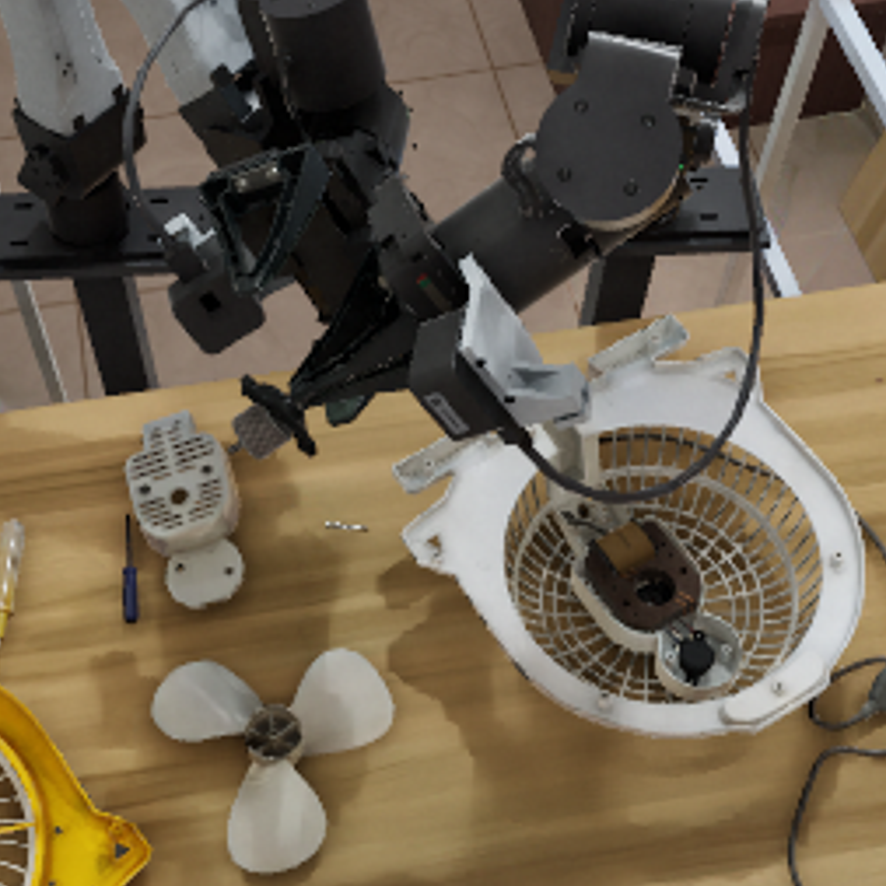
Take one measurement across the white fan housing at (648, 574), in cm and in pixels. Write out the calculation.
Physical span: about 24.3 cm
Edge pixels: (480, 612), (858, 528)
Apparent span = sqrt((858 - 480)^2 + (612 - 528)^2) = 387 px
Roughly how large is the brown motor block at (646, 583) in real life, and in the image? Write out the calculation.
Physical span: about 7.3 cm
Edge pixels: (608, 532), (675, 621)
Apparent span = sqrt((675 - 608)^2 + (621 - 532)^2) = 111 px
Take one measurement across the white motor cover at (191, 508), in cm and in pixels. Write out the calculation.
Physical span: about 7.1 cm
Edge pixels: (140, 526), (237, 494)
Apparent span = sqrt((237 - 140)^2 + (526 - 494)^2) = 102 px
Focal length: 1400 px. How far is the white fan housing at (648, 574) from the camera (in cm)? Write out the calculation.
Distance = focal length * physical span / apparent span = 1400 * 24.3 / 387 = 87.9 cm
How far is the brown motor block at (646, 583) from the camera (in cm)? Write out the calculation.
Distance = focal length * physical span / apparent span = 1400 * 7.3 / 111 = 92.1 cm
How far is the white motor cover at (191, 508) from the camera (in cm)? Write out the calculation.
Distance = focal length * physical span / apparent span = 1400 * 7.1 / 102 = 97.5 cm
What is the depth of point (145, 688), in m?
0.931
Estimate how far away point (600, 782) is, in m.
0.891
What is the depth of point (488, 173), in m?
2.428
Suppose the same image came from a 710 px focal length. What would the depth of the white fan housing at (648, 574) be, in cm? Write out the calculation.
Distance = focal length * physical span / apparent span = 710 * 24.3 / 387 = 44.6 cm
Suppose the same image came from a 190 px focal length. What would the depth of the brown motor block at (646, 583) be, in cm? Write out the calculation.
Distance = focal length * physical span / apparent span = 190 * 7.3 / 111 = 12.5 cm
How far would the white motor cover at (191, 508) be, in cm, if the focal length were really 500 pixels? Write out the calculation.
Distance = focal length * physical span / apparent span = 500 * 7.1 / 102 = 34.8 cm
